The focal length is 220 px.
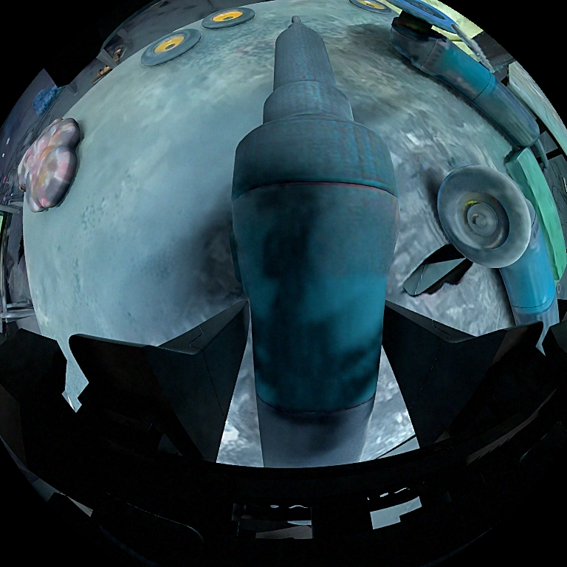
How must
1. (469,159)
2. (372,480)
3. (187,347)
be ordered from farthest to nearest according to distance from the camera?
(469,159) > (187,347) > (372,480)

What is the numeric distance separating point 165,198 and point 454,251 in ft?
1.323

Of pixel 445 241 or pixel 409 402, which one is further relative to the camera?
pixel 445 241

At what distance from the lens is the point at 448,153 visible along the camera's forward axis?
16.1cm

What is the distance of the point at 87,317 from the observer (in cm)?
16.9

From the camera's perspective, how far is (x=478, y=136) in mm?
155

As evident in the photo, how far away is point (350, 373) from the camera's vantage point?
7.2cm

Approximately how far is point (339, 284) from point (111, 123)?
0.323 m

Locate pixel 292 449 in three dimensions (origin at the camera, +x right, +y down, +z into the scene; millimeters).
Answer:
(4, 70, 75)

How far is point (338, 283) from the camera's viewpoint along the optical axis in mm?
69

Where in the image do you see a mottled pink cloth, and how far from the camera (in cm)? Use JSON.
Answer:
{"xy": [52, 190], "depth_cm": 14.3}

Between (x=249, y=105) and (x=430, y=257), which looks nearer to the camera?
(x=249, y=105)

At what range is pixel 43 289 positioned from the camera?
171 millimetres

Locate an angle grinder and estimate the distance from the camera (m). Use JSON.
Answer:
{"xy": [507, 229], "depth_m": 0.105}

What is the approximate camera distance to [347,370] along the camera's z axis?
0.072 m

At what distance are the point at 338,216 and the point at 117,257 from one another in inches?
7.99

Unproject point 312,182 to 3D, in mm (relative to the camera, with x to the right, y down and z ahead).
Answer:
(9, -31, 63)

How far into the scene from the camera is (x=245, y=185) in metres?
0.068

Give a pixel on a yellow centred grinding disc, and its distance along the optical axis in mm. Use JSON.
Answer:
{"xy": [175, 56], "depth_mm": 157}

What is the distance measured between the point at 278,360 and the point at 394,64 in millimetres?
347
